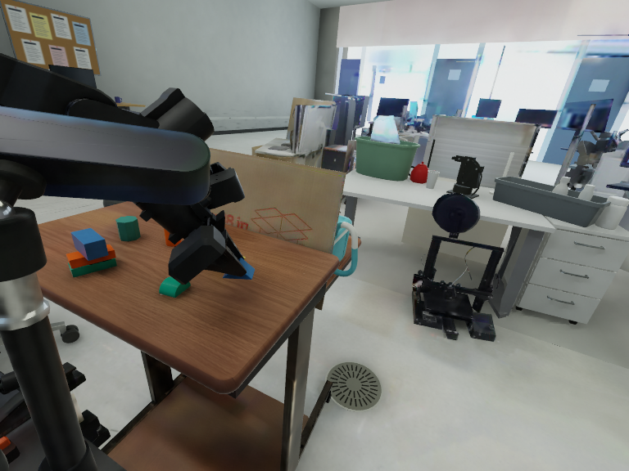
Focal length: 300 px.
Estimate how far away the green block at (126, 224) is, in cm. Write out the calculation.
Physical span ≈ 5.3 cm
Endpoints: (125, 215), (130, 241)
Span in pixels = √((130 − 125)² + (241 − 215)²) = 26 px
Distance = focal length × physical span ÷ span in pixels = 300 × 5.3 ÷ 26 = 61.2 cm
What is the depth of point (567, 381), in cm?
131.0
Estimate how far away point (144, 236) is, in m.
0.61
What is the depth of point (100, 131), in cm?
15.1
